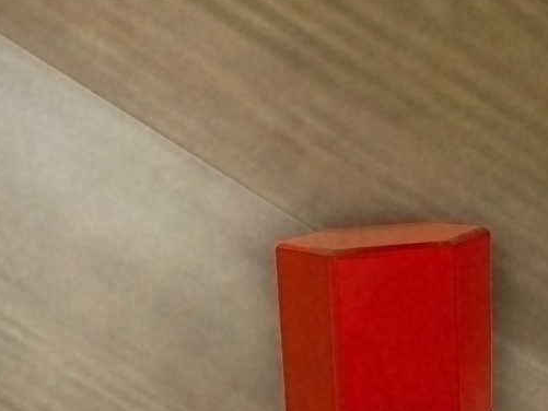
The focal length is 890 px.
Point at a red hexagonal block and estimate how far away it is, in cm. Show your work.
Location: (382, 387)
Edges: (281, 346), (491, 332)
Apparent size = √((491 − 281)² + (346 − 332)²) = 210 px
Real size ≈ 4.2 cm
Distance from the camera = focal length × real size / apparent size = 890 × 4.2 / 210 = 17.8 cm
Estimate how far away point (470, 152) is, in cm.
19.2
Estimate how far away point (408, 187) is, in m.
0.194
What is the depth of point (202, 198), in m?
0.195
